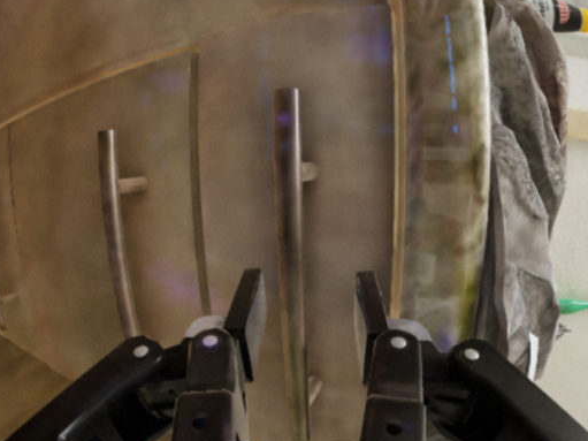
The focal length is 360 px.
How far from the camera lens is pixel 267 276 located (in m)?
0.202

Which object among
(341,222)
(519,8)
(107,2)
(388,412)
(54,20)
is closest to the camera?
(388,412)

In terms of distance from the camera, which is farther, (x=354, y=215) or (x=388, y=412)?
(x=354, y=215)

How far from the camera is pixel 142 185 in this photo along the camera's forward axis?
0.223 metres

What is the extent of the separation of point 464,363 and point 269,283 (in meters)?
0.139

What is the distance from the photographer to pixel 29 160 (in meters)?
0.293

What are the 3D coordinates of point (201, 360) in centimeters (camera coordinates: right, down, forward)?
(-2.3, 3.3, 7.9)

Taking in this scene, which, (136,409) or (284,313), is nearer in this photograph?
(136,409)

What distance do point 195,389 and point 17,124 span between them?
0.386m

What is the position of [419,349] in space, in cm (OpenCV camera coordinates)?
(3.1, 3.2, 8.1)

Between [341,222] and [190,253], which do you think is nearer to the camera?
[341,222]

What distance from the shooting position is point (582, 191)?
536 millimetres

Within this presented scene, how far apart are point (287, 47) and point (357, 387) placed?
0.195 m

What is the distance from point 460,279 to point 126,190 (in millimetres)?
196

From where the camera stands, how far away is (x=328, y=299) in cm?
18.9

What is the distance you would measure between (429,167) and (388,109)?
46 millimetres

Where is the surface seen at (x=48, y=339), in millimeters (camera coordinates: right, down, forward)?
(-289, 129, 333)

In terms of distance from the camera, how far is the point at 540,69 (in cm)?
21.4

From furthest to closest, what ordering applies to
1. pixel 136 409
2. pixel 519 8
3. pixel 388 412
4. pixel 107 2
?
pixel 107 2, pixel 519 8, pixel 136 409, pixel 388 412

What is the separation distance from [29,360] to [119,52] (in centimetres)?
78.4

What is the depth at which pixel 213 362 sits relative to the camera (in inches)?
3.10

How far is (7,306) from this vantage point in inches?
14.99

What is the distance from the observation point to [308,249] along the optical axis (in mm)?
189
